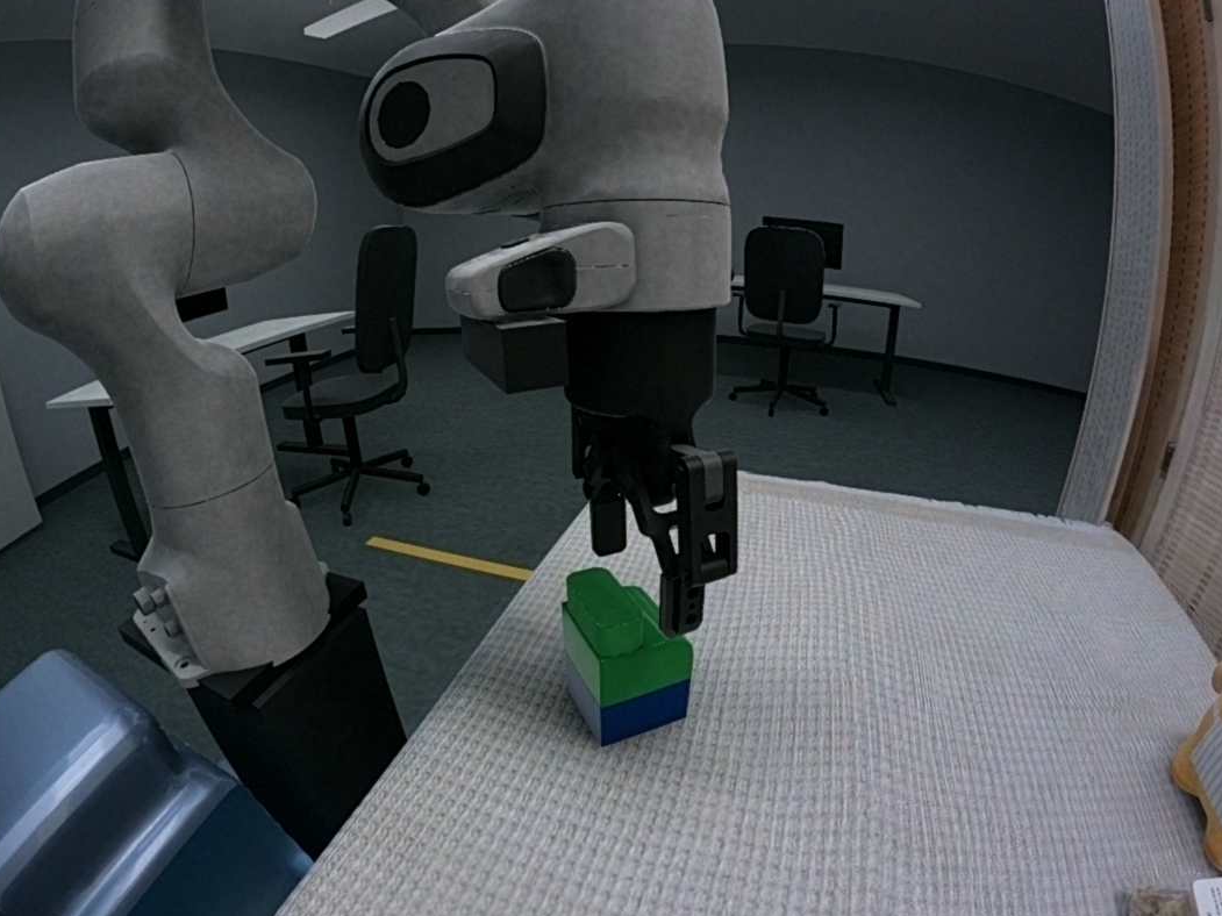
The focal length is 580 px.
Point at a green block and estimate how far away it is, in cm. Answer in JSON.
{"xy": [621, 671], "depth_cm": 32.5}
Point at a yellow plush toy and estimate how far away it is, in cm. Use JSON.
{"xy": [1203, 764], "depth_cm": 21.7}
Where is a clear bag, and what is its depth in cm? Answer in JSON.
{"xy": [1135, 909], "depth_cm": 17.6}
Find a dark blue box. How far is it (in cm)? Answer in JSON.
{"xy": [636, 720], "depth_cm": 35.2}
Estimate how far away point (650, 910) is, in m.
0.251
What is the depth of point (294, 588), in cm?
41.1
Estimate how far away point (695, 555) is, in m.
0.245
